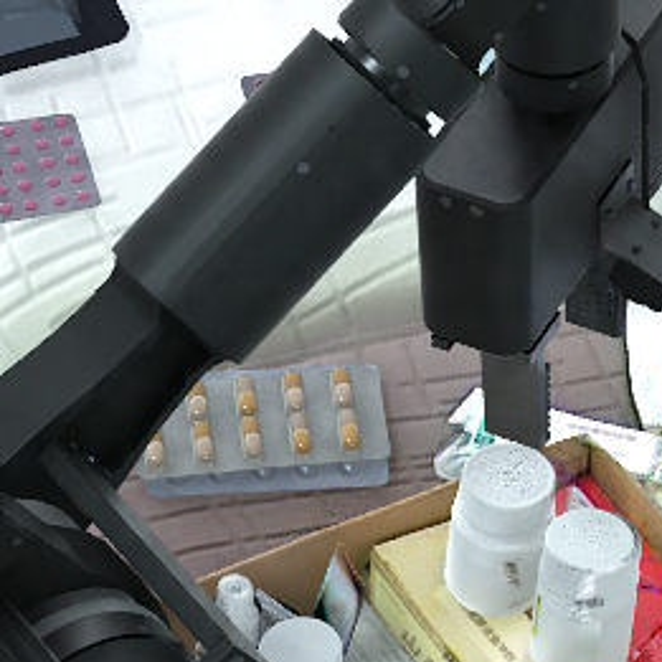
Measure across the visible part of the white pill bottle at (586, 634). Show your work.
Physical size: about 3.9 cm
Opposite edges: (530, 627), (631, 640)
Size in the image = sqrt((631 - 530)^2 + (640 - 627)^2) = 102 px
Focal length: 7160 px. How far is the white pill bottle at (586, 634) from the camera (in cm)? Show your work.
Depth = focal length * physical size / size in the image = 7160 * 3.9 / 102 = 273.8 cm
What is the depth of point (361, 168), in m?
2.417
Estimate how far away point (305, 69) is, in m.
2.418
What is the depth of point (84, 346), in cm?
243.1
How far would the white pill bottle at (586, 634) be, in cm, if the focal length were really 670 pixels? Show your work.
Depth = focal length * physical size / size in the image = 670 * 3.9 / 102 = 25.6 cm
